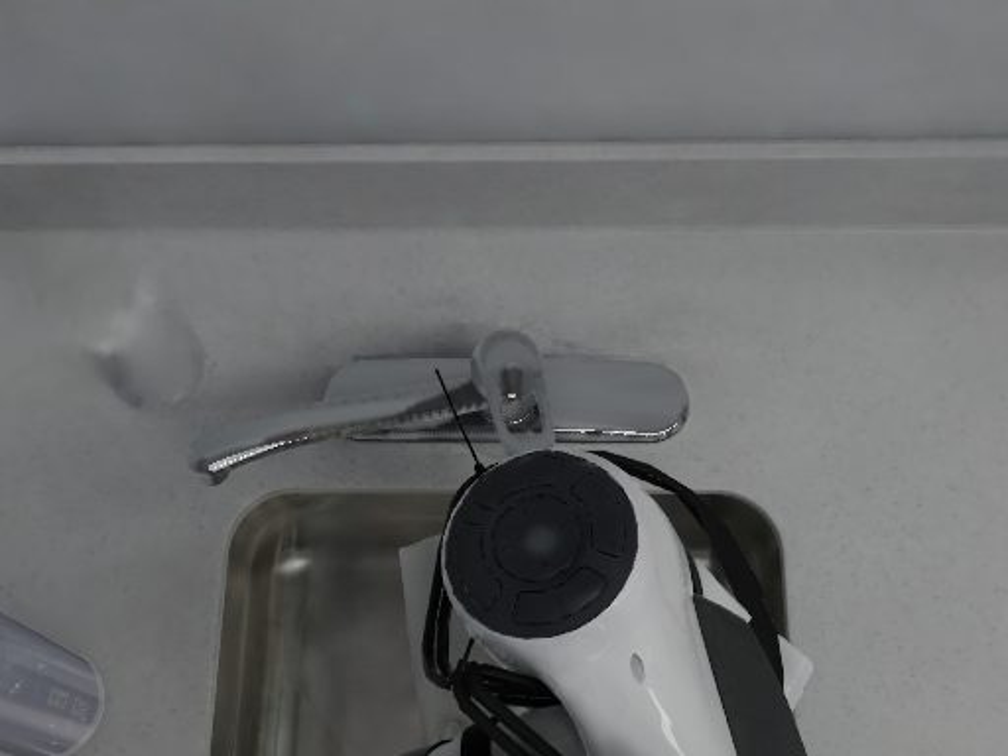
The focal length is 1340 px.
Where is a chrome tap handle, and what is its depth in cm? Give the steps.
Pixel: (499, 357)
Opposite edges: (484, 396), (546, 386)
Size in the image = sqrt((546 - 484)^2 + (396 - 386)^2) = 63 px
Real size ≈ 4.0 cm
Depth = focal length * real size / size in the image = 1340 * 4.0 / 63 = 85.1 cm
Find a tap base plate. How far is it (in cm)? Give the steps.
Pixel: (613, 392)
Opposite edges: (616, 360), (616, 442)
Size in the image = 442 - 360 = 82 px
Real size ≈ 5.9 cm
Depth = focal length * real size / size in the image = 1340 * 5.9 / 82 = 96.4 cm
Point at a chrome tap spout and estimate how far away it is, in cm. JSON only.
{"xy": [233, 443], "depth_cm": 78.5}
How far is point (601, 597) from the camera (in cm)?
43.8
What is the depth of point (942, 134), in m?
0.894
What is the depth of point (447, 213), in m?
0.975
